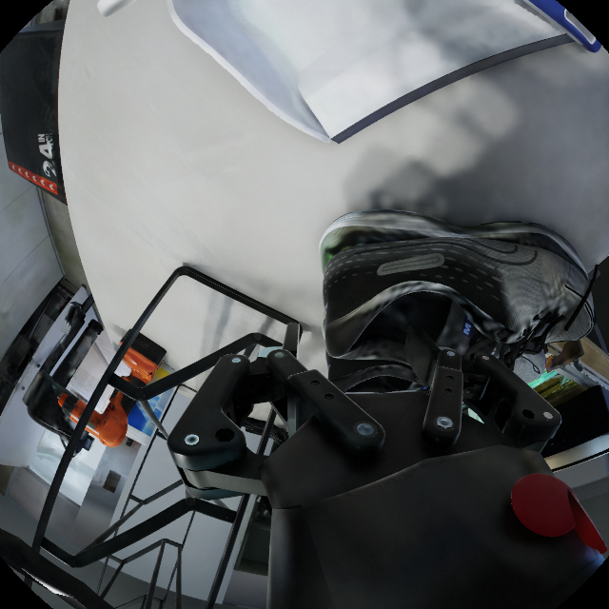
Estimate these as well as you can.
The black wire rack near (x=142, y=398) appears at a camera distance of 8.8 in.
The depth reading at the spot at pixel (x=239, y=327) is 15.5 in.
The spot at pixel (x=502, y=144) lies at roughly 5.3 in from the camera.
